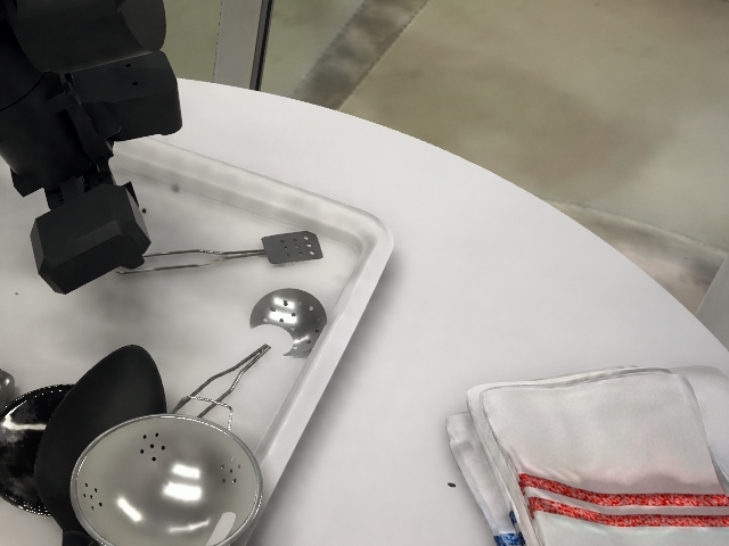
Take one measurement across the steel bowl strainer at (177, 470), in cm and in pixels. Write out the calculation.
Actual size ≈ 9.7 cm
Edges: (72, 470), (260, 470)
Size in the image = 260 - 72 = 188 px
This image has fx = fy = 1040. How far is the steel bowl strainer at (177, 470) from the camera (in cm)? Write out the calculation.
Distance from the camera = focal length * actual size / size in the image = 1040 * 9.7 / 188 = 53.7 cm
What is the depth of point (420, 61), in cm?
253.0
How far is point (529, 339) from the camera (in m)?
0.747
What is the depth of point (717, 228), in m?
2.227
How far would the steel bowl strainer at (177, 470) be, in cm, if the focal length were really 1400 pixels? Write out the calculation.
Distance from the camera = focal length * actual size / size in the image = 1400 * 9.7 / 188 = 72.2 cm
